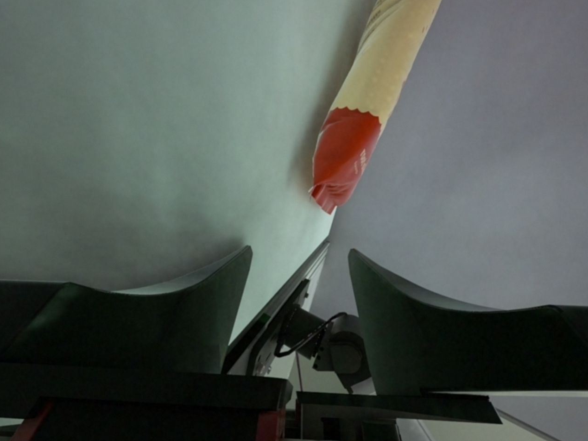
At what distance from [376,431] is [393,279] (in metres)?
0.05

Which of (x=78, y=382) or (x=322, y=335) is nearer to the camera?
(x=78, y=382)

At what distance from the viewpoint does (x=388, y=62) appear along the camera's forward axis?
17.7cm

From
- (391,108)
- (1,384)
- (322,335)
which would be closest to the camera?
(1,384)

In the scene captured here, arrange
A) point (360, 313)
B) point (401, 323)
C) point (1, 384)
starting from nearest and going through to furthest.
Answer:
1. point (1, 384)
2. point (401, 323)
3. point (360, 313)

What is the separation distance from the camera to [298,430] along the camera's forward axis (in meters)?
0.08

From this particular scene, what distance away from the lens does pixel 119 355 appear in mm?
46

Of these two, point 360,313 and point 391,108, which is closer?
point 360,313

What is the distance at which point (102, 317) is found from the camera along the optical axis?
0.04m

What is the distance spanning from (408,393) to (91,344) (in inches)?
3.73

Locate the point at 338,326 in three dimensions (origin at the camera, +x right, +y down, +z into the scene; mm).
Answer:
(68, 163, 299)

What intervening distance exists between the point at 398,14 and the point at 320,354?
39.6cm

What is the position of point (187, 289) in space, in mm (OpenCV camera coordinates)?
(-39, 25, 71)

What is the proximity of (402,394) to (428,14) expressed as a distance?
0.29 meters

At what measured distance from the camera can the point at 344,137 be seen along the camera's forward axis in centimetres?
17.6

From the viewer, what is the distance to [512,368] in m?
0.04

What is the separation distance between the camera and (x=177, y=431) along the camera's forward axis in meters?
0.02

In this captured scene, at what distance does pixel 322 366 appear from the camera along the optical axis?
0.28 m

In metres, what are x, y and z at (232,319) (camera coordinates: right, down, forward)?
(-0.037, 0.059, 0.117)

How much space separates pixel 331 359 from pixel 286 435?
22.9cm

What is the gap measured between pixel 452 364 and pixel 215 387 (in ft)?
0.19

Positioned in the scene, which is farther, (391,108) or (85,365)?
(391,108)

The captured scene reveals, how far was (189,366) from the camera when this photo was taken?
0.248 feet
